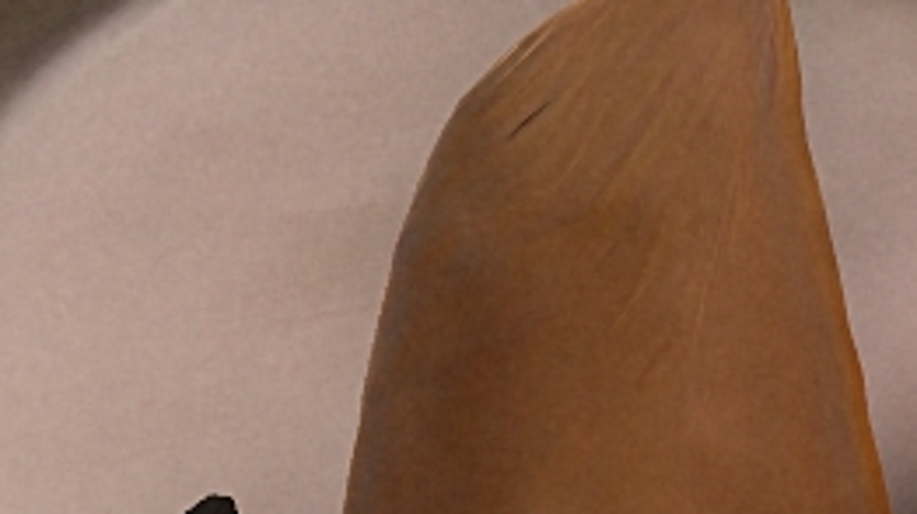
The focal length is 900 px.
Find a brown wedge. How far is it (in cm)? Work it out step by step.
Position in the image: (670, 270)
Endpoints: (353, 441), (853, 342)
Size in pixels = √((853 − 353)² + (441 − 342)²) = 510 px
Real size ≈ 5.4 cm
Depth = focal length × real size / size in pixels = 900 × 5.4 / 510 = 9.5 cm
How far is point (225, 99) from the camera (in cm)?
12.1
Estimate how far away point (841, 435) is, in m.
0.087
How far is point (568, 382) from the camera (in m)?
0.090
